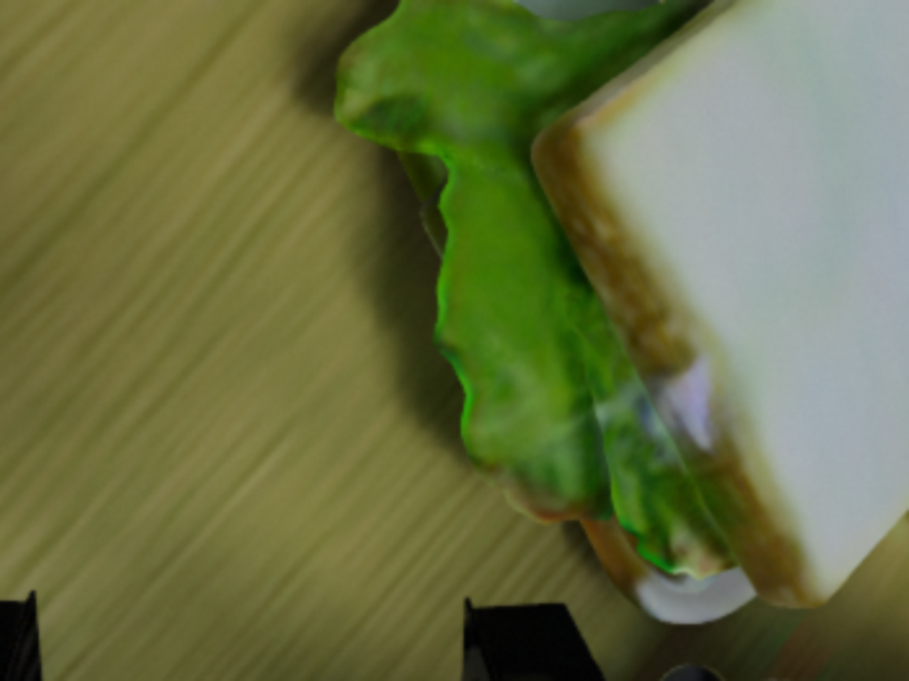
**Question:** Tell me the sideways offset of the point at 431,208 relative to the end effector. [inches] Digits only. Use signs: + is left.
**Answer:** -1.3

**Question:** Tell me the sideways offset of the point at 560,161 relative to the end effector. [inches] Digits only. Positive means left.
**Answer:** -2.0

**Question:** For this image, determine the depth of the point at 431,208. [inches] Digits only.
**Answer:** 10.7

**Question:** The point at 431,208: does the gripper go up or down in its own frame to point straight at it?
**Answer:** up

